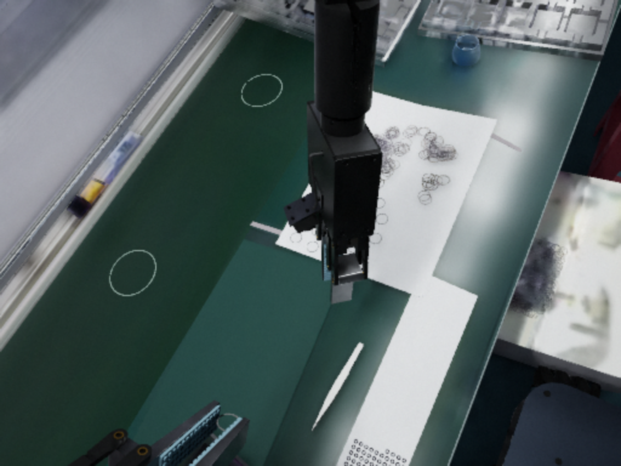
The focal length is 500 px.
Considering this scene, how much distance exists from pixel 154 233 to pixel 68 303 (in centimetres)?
16.4

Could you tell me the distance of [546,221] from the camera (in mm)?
1044

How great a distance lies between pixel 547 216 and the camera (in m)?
1.048

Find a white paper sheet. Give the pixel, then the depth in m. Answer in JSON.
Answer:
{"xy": [408, 240], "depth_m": 0.695}

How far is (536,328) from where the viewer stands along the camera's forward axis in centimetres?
94.8

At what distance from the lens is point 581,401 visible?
984 millimetres

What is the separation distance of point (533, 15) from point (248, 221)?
1.875 ft

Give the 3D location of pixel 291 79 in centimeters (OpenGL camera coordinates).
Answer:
(-3.3, 27.2, -88.7)

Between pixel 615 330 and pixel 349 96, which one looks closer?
pixel 349 96

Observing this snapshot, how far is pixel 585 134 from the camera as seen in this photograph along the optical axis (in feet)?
5.120

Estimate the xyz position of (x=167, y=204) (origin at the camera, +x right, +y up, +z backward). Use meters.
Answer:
(-0.231, 0.046, -0.811)

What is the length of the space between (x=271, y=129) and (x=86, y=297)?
1.295 ft

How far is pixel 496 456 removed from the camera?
1201 millimetres

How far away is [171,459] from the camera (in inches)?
12.68

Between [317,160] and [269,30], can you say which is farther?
[269,30]

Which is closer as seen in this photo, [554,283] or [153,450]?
[153,450]

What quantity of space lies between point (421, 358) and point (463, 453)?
74.9cm

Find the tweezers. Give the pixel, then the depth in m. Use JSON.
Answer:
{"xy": [343, 375], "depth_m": 0.623}

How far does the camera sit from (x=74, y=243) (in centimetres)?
80.8
